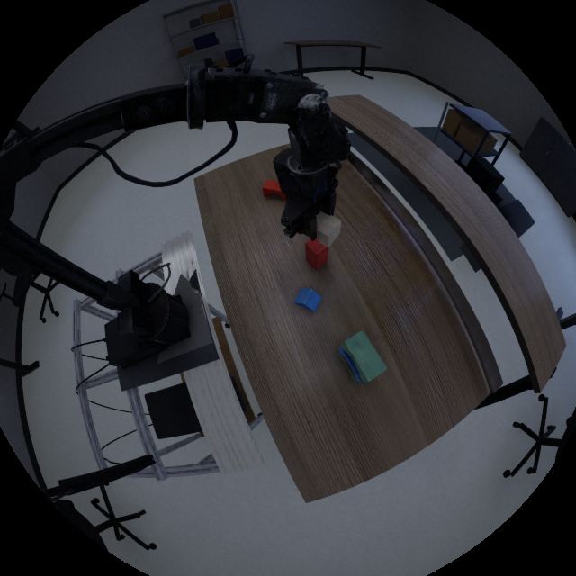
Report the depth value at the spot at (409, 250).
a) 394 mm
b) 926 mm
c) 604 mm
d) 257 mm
a) 394 mm

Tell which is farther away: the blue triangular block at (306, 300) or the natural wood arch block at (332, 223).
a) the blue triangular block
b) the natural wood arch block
a) the blue triangular block

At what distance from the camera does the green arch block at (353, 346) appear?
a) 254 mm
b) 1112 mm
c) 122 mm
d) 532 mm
a) 254 mm

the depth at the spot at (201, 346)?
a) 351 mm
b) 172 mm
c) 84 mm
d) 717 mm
a) 351 mm

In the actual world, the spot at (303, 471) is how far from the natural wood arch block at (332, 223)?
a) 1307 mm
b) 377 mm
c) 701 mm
b) 377 mm

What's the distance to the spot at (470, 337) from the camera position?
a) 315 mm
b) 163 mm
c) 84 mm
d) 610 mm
a) 315 mm

